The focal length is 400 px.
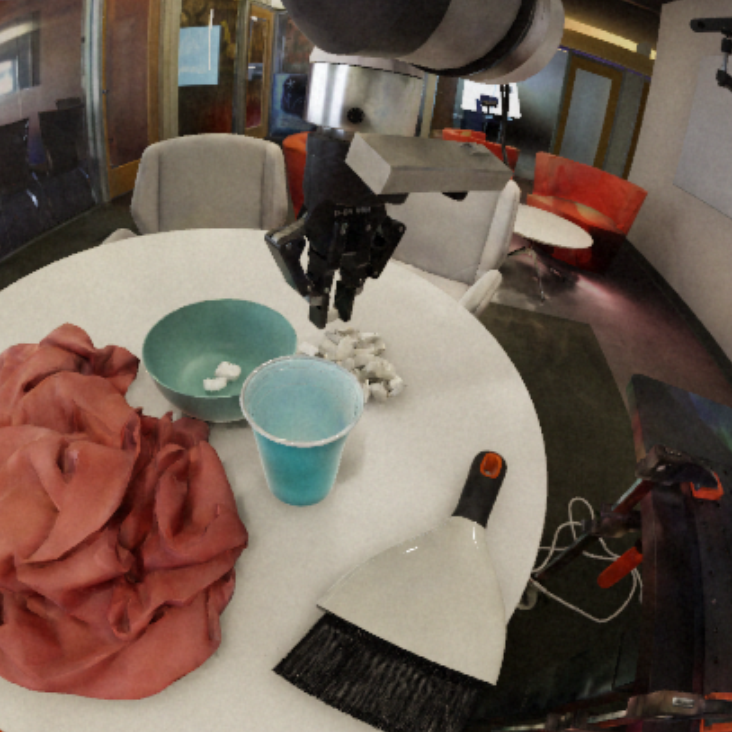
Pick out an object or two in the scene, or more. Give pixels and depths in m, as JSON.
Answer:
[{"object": "blue plastic cup", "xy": [303, 448], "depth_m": 0.276}, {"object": "red cloth", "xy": [8, 583], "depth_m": 0.176}, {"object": "brush", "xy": [445, 642], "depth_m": 0.244}, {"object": "teal bowl", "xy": [254, 333], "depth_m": 0.491}]

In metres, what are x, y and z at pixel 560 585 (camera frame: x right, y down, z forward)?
(0.576, 0.670, 1.000)

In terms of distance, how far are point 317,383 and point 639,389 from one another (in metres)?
0.377

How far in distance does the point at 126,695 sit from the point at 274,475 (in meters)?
0.218

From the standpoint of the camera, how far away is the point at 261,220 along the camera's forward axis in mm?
1340

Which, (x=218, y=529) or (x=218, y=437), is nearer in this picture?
(x=218, y=529)

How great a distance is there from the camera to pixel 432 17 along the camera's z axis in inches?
4.50

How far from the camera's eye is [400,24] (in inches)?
4.46

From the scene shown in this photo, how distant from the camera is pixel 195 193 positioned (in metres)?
1.251

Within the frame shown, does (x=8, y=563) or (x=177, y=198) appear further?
(x=177, y=198)

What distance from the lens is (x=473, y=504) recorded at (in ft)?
1.111

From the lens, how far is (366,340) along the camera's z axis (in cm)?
53.8

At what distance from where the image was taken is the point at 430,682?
0.228m

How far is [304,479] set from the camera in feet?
1.029

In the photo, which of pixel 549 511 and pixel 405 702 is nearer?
pixel 405 702

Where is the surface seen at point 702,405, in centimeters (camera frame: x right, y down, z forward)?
(43.3, 6.9, 39.8)

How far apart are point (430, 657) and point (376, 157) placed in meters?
0.324

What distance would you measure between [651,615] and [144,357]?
1.667ft
